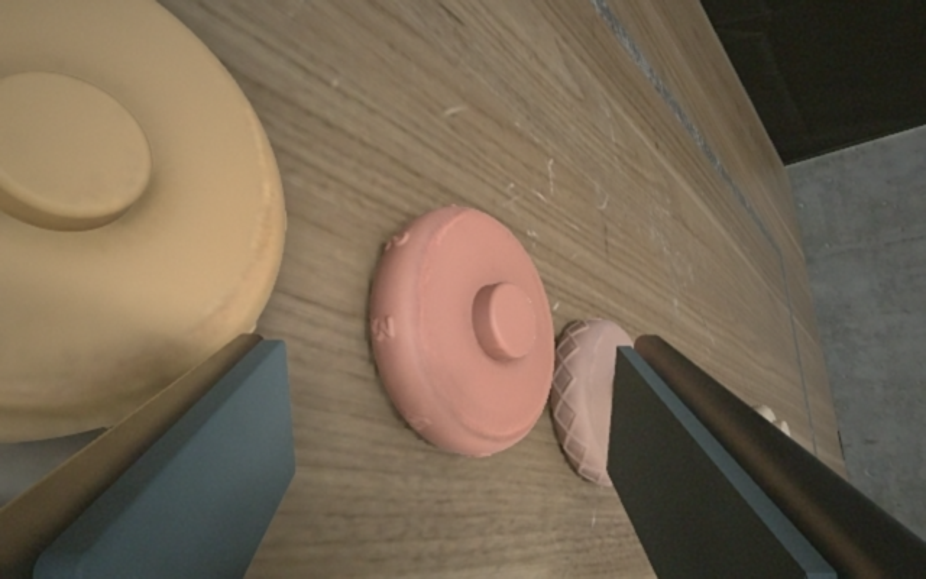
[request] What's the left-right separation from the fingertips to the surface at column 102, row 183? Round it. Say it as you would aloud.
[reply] Left six centimetres.
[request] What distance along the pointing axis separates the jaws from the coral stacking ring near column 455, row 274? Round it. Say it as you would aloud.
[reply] Nine centimetres.
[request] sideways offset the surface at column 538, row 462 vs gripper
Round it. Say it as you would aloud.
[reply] Right three centimetres.
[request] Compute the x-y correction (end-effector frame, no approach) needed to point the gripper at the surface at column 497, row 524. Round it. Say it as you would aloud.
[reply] Right one centimetre; down nine centimetres.
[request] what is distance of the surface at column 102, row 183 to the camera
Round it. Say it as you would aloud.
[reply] Nine centimetres.
